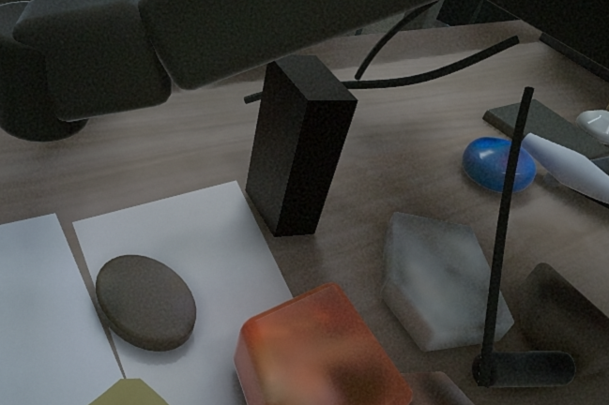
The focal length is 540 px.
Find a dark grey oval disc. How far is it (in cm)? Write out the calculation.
Location: (127, 284)
Opposite edges: (96, 278), (194, 327)
Size in pixels = sqrt((194 - 96)^2 + (327 - 278)^2) = 110 px
Actual size ≈ 7.2 cm
Distance = focal length * actual size / size in pixels = 540 * 7.2 / 110 = 35.3 cm
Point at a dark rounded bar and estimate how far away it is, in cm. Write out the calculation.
Location: (555, 362)
Opposite edges: (532, 350), (532, 387)
Size in pixels = 387 - 350 = 37 px
Actual size ≈ 2.4 cm
Distance = focal length * actual size / size in pixels = 540 * 2.4 / 37 = 35.0 cm
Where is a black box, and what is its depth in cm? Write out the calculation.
Location: (282, 191)
Opposite edges: (285, 236), (316, 56)
Size in pixels = sqrt((316 - 285)^2 + (236 - 56)^2) = 183 px
Actual size ≈ 13.7 cm
Distance = focal length * actual size / size in pixels = 540 * 13.7 / 183 = 40.4 cm
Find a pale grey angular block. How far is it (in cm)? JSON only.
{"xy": [436, 268], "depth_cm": 40.2}
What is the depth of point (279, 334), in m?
0.305
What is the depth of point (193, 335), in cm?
35.3
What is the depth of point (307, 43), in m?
0.215
